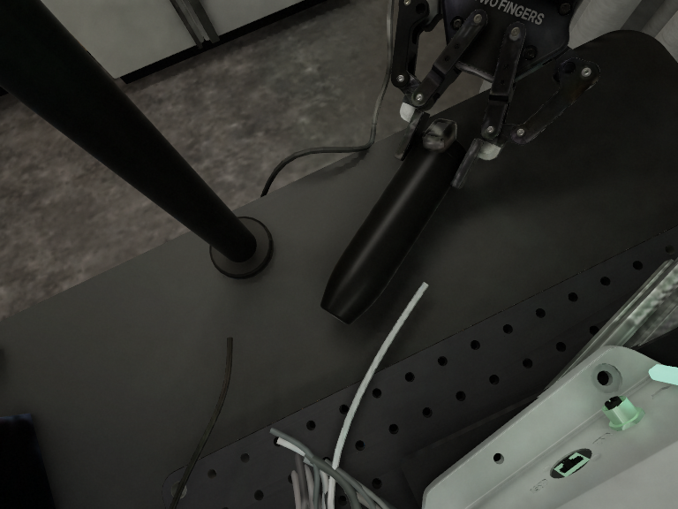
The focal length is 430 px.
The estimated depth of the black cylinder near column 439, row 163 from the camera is 299 millimetres.
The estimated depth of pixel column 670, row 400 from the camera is 210 millimetres.
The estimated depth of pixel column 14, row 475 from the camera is 299 millimetres.
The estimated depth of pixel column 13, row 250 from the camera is 1419 millimetres.
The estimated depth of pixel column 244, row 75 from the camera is 1466 millimetres.
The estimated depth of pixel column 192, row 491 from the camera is 296 millimetres.
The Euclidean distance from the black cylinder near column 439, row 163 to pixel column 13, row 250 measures 1599 millimetres.
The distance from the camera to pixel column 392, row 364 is 303 millimetres.
